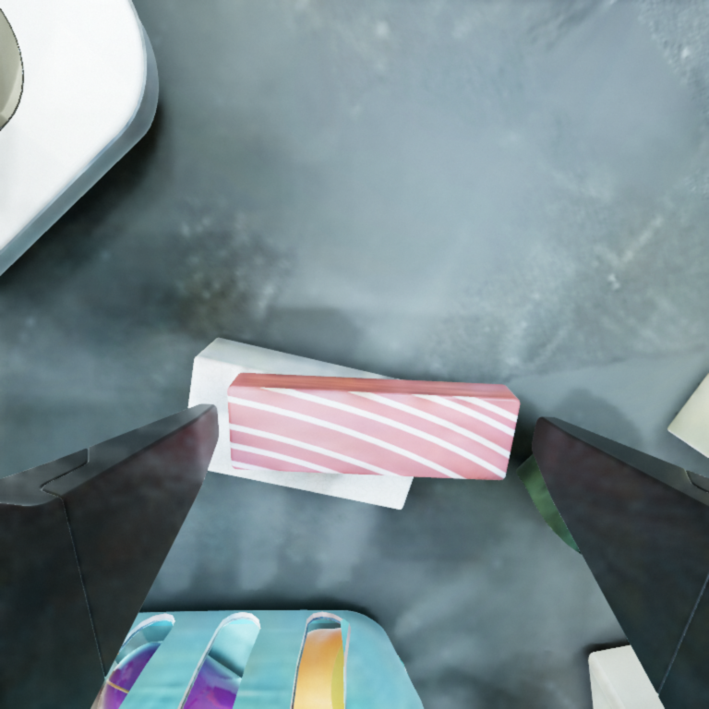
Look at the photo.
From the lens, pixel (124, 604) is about 0.072 metres away.
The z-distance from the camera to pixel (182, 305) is 0.127 metres.
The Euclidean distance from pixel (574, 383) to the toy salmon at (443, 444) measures 0.060 metres.
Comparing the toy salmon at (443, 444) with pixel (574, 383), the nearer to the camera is the toy salmon at (443, 444).
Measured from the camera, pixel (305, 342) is 0.131 metres away.
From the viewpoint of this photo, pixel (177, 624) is 0.151 metres away.
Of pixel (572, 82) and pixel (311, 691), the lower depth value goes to pixel (572, 82).
